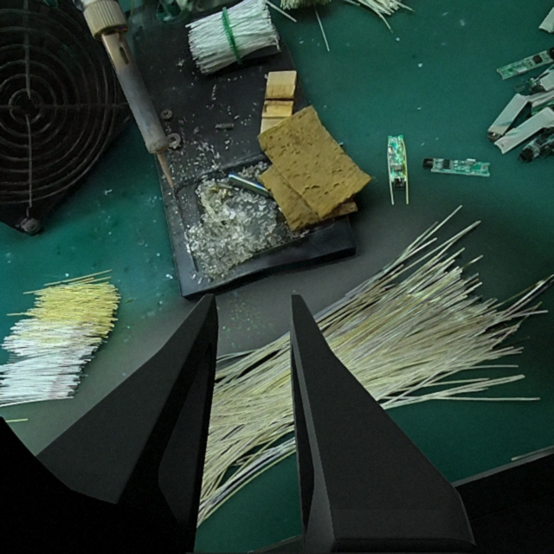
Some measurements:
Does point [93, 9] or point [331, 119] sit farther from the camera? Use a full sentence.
As for point [93, 9] and point [331, 119], the farther away is point [331, 119].

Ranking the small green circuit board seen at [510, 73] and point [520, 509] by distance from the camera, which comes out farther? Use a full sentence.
When the small green circuit board seen at [510, 73] and point [520, 509] are compared by camera distance, the farther is point [520, 509].

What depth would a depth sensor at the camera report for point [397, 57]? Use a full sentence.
The depth at point [397, 57] is 10.3 inches.

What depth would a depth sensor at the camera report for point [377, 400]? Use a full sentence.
Point [377, 400] has a depth from the camera of 7.7 inches.

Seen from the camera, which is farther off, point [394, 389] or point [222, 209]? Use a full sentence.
Of point [394, 389] and point [222, 209], the camera is farther from point [222, 209].

